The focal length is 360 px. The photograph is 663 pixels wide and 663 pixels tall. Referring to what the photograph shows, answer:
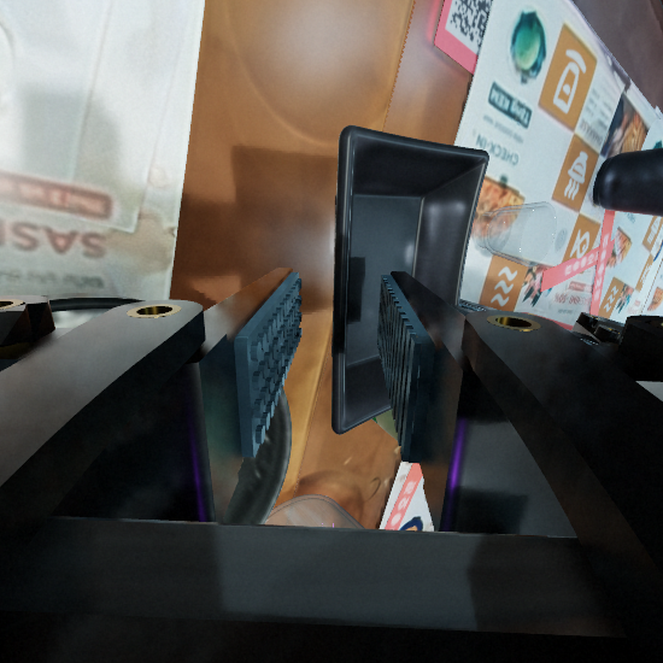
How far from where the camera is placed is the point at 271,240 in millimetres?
227

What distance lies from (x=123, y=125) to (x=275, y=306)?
0.148 meters

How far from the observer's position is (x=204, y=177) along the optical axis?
19.1 cm

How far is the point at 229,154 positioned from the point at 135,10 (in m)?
0.064

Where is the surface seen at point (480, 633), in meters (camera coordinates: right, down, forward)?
(0.006, 0.013, 0.015)

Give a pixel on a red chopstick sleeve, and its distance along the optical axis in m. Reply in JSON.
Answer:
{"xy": [555, 279], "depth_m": 0.442}

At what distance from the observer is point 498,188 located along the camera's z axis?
33.1cm

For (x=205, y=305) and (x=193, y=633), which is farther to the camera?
(x=205, y=305)

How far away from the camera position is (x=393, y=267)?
0.463 feet

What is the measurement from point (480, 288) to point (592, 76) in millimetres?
235

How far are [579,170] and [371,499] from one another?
0.429 meters

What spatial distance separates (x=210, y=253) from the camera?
206 millimetres

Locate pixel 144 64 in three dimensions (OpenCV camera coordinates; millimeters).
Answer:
(-83, -118, 160)

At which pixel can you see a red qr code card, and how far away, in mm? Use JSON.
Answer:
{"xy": [465, 46], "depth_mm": 264}

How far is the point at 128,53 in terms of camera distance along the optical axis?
0.156 m

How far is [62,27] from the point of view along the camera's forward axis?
14.2 cm

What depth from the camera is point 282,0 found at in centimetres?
18.7

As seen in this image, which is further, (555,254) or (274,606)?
(555,254)

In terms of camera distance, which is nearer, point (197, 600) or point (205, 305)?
point (197, 600)

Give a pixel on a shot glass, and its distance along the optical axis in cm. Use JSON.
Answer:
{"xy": [514, 239], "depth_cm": 29.3}
